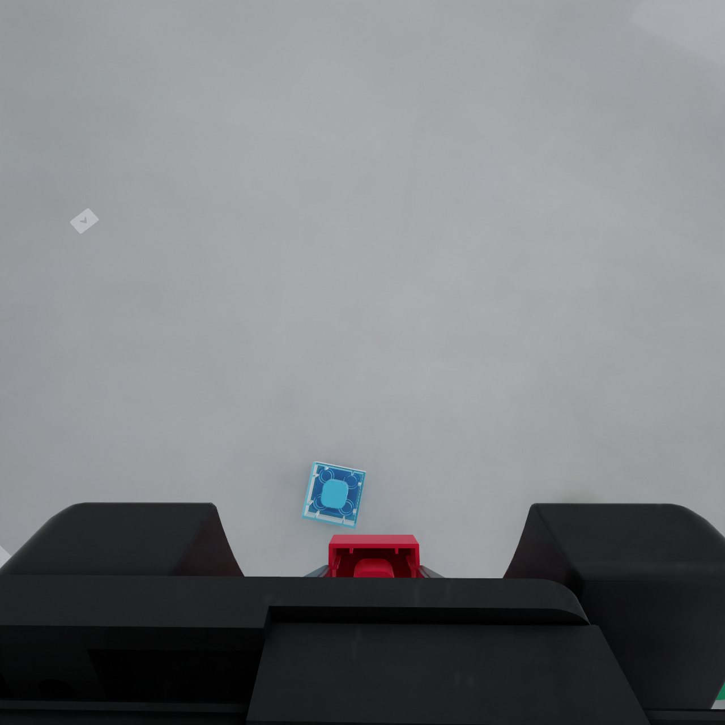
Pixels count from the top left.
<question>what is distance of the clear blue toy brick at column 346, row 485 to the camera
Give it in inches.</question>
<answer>around 10 inches</answer>
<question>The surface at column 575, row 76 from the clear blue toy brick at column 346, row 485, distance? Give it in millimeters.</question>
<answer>around 365 millimeters</answer>
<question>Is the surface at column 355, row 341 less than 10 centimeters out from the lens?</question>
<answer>no</answer>
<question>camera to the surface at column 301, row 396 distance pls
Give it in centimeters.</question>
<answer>around 27 centimeters</answer>
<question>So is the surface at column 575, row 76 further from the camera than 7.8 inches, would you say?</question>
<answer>yes</answer>
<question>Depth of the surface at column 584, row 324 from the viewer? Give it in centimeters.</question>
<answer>around 28 centimeters</answer>
